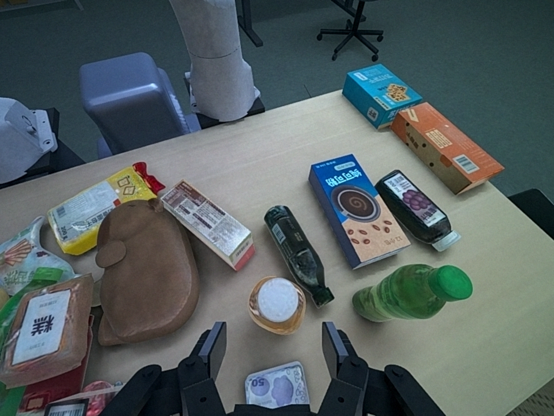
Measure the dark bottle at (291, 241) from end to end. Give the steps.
Real size ≈ 15.4 cm
Edges: (271, 207), (320, 290)
Size in pixels = sqrt((320 - 271)^2 + (290 - 207)^2) = 96 px
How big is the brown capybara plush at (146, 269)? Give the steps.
Real size ≈ 21.0 cm
Edges: (144, 199), (149, 340)
Size in pixels = sqrt((149 - 144)^2 + (340 - 199)^2) = 141 px
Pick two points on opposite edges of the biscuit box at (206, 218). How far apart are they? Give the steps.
Real size ≈ 17.1 cm
Edges: (171, 188), (250, 257)
Size in pixels = sqrt((250 - 171)^2 + (257 - 188)^2) = 105 px
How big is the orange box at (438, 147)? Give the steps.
Real size ≈ 22.8 cm
Edges: (397, 112), (482, 183)
Size in pixels = sqrt((482 - 397)^2 + (183 - 112)^2) = 111 px
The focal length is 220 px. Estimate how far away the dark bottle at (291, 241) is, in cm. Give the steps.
Distance = focal length * real size / size in pixels = 220 * 15.4 / 96 = 35.3 cm
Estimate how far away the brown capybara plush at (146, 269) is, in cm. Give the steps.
Distance = focal length * real size / size in pixels = 220 * 21.0 / 141 = 32.8 cm
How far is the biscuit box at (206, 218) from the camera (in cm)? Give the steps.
Distance = focal length * real size / size in pixels = 220 * 17.1 / 105 = 35.8 cm
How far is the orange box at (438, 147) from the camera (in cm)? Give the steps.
Distance = focal length * real size / size in pixels = 220 * 22.8 / 111 = 45.2 cm
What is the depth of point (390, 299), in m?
0.26
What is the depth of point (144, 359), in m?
0.33
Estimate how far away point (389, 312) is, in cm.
27.9
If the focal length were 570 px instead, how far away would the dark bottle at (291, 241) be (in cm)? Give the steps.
Distance = focal length * real size / size in pixels = 570 * 15.4 / 96 = 91.4 cm
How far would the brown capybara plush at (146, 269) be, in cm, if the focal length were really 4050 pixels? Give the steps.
Distance = focal length * real size / size in pixels = 4050 * 21.0 / 141 = 603.2 cm
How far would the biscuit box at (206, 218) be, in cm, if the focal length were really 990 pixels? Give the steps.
Distance = focal length * real size / size in pixels = 990 * 17.1 / 105 = 161.2 cm
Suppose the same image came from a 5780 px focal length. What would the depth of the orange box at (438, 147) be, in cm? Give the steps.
Distance = focal length * real size / size in pixels = 5780 * 22.8 / 111 = 1187.2 cm
